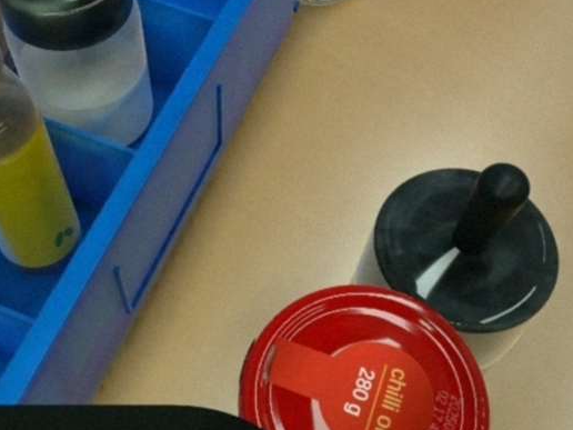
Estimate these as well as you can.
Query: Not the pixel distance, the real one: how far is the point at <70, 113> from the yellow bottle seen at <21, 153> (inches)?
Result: approximately 3.2 inches
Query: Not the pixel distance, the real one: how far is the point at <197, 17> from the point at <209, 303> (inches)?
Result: approximately 5.4 inches
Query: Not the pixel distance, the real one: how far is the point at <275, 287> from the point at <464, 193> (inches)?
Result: approximately 5.0 inches
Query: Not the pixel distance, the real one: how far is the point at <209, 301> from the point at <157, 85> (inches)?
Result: approximately 5.1 inches
